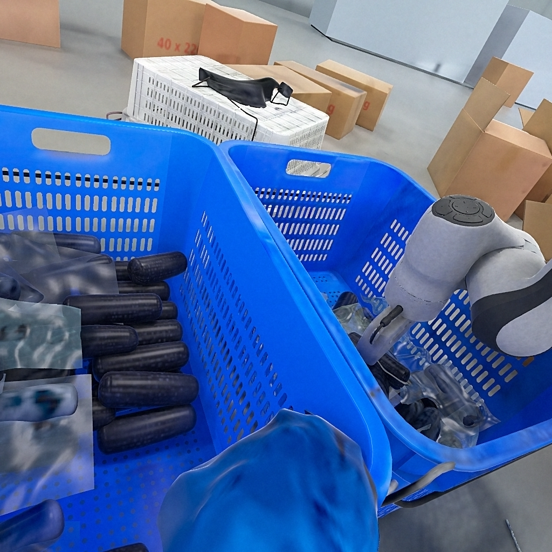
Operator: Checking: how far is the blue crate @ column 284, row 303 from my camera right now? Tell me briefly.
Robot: The blue crate @ column 284, row 303 sits 42.6cm from the camera.
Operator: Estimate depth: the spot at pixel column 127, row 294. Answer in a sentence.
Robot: The distance from the camera to the spot at pixel column 127, row 294 comes out to 57.7cm.
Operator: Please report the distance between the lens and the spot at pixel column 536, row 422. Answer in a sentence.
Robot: Seen from the camera, the spot at pixel column 536, row 422 lies at a depth of 59.8cm.
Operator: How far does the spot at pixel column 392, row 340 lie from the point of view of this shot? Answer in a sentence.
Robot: The z-distance from the camera to the spot at pixel column 392, row 340 is 59.7cm.
